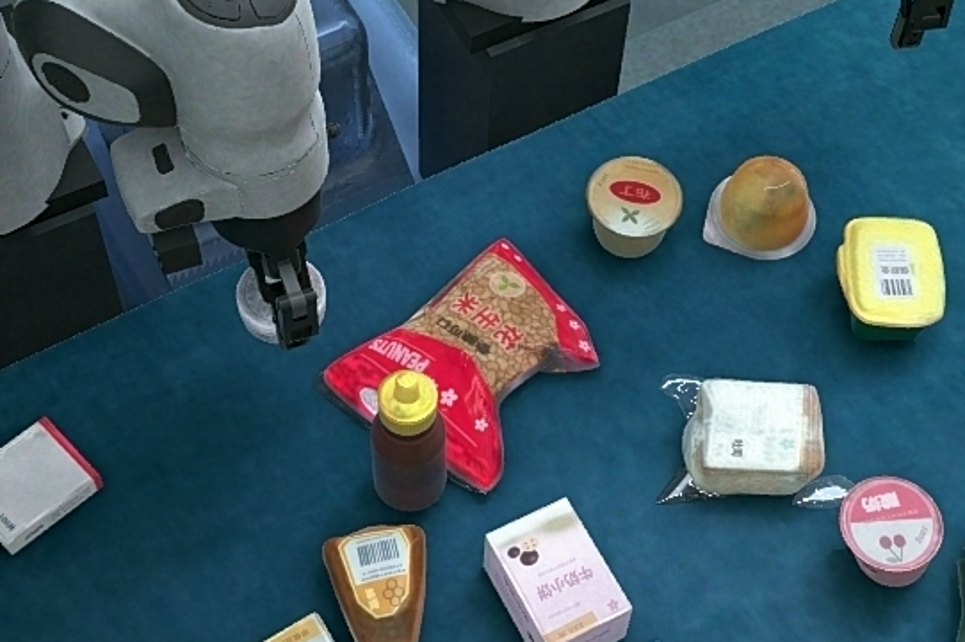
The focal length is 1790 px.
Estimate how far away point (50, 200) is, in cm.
141.1
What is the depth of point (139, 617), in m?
1.267
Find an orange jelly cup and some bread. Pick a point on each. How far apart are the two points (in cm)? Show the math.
Orange jelly cup: at (773, 216), depth ≈ 142.6 cm
Bread: at (777, 443), depth ≈ 132.4 cm
Gap in the image plane ≈ 17.7 cm
Depth gap = 142.6 − 132.4 = 10.2 cm
Total distance = √(gap in the image plane² + depth gap²) = √(17.7² + 10.2²) = 20.4 cm
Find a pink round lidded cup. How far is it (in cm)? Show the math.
Position in the image: (901, 530)
Edge pixels: (865, 480), (920, 574)
Size in pixels = √((920 − 865)² + (574 − 480)²) = 109 px
Physical size ≈ 8.0 cm
Distance from the camera = focal length × physical size / size in pixels = 1790 × 8.0 / 109 = 131.4 cm
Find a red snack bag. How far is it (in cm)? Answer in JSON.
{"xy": [515, 326], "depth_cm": 137.0}
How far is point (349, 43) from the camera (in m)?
1.515
